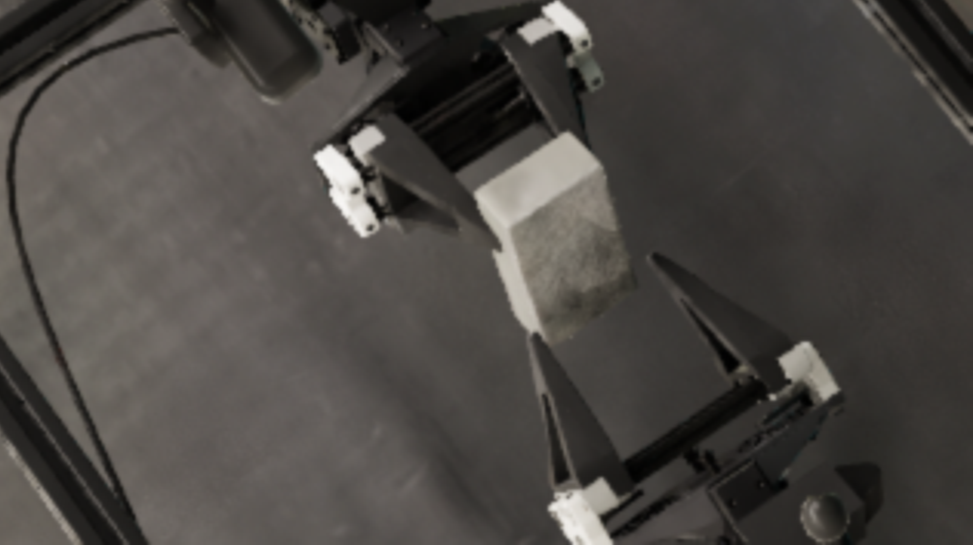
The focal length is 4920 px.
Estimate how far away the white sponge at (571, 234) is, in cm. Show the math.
Actual size: about 6.4 cm
Edges: (496, 260), (618, 219)
Apparent size = sqrt((618 - 496)^2 + (260 - 219)^2) = 129 px
Distance from the camera = focal length * actual size / apparent size = 4920 * 6.4 / 129 = 244.1 cm
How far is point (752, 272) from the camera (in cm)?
274.0
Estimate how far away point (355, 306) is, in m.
2.747
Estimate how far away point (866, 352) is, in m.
2.718
